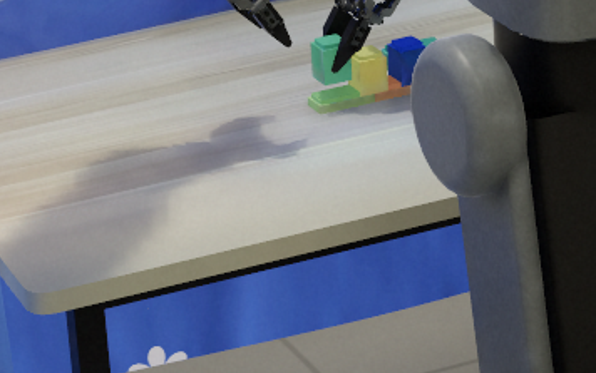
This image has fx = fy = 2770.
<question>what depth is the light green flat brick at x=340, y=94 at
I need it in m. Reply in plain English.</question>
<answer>Looks like 2.89 m.</answer>
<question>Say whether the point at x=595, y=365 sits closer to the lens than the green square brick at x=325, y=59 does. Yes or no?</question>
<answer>yes</answer>
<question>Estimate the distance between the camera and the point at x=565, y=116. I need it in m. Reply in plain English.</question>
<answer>Roughly 2.39 m.</answer>
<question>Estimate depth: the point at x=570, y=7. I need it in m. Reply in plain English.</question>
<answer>The camera is 2.32 m from the point at x=570, y=7.</answer>
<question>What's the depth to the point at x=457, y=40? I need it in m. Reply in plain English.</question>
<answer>Around 2.40 m.</answer>
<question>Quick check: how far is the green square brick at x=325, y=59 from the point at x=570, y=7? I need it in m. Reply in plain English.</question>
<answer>I'd say 0.58 m.</answer>
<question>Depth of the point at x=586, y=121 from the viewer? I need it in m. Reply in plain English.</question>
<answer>Roughly 2.40 m.</answer>
